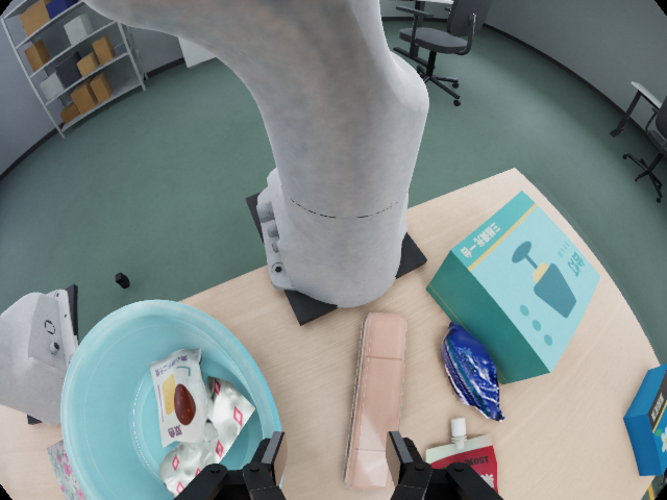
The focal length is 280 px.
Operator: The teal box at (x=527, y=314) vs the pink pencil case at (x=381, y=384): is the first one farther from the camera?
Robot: Nope
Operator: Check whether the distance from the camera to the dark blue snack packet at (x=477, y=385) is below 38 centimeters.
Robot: Yep
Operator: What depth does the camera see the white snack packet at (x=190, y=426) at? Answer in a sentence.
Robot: I'd estimate 21.4 centimeters.
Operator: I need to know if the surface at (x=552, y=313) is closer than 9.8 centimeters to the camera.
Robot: Nope
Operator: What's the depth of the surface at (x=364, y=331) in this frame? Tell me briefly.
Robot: Close to 29.0 centimeters.
